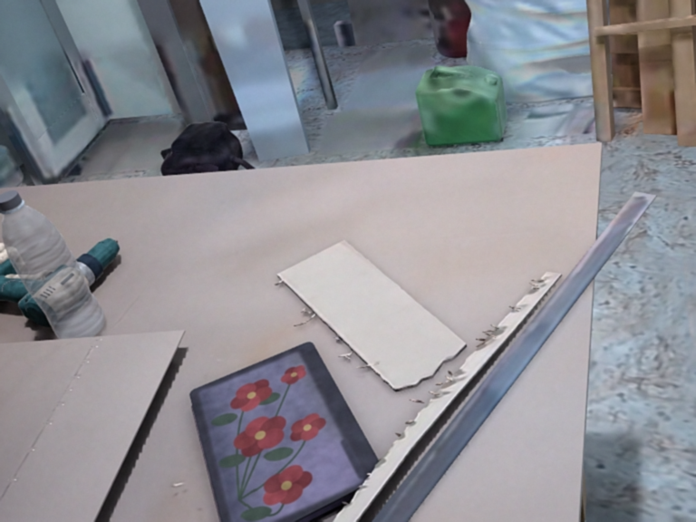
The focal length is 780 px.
Operator: Checking: how far is the off-white rectangular board near (x=358, y=284) from my camera right now in centimetres?
Robot: 105.2 cm.
Operator: Depth comparison between the tablet near (x=304, y=430) and the clear plastic bottle near (x=54, y=289): which is farther?
Robot: The clear plastic bottle.
Operator: From the long metal straightedge near (x=436, y=465), how far is the long off-white strip near (x=371, y=488) in centimetres?
Robot: 7.3 cm.
Operator: Between the long off-white strip near (x=371, y=488) and the spot at (x=199, y=448), which is further from where the shot was taken?
Robot: The spot at (x=199, y=448).
